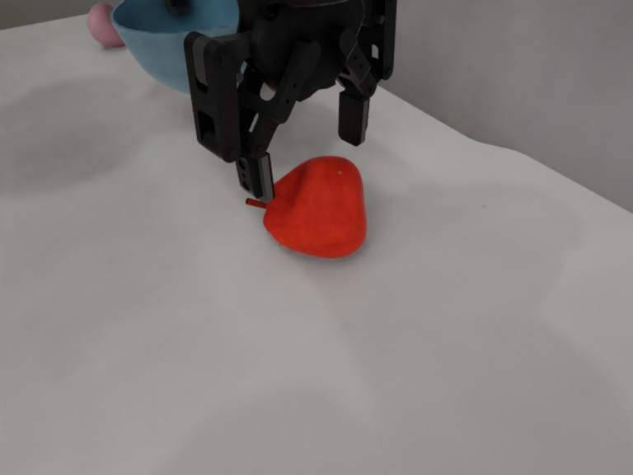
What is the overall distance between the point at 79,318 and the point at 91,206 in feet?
0.430

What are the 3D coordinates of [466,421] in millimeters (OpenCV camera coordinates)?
(88, 109, 225)

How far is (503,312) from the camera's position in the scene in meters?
0.276

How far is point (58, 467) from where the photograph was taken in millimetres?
214

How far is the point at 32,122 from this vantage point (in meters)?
0.481

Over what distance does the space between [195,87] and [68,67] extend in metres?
0.556

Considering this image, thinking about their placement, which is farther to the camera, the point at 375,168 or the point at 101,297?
the point at 375,168

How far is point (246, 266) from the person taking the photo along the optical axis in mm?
311

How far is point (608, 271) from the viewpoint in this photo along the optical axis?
0.298 m

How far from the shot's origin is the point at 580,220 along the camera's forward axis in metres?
0.337

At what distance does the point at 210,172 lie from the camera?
39.9 centimetres

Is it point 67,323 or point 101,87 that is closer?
point 67,323

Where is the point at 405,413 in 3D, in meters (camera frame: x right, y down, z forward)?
(0.053, 0.106, 0.229)

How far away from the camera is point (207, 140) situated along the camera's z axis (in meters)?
0.207

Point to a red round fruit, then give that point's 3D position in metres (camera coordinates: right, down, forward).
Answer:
[324,228], at (0.006, -0.006, 0.273)

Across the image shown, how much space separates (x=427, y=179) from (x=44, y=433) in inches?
14.12

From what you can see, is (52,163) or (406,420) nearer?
(406,420)

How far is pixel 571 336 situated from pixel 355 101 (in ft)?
0.724
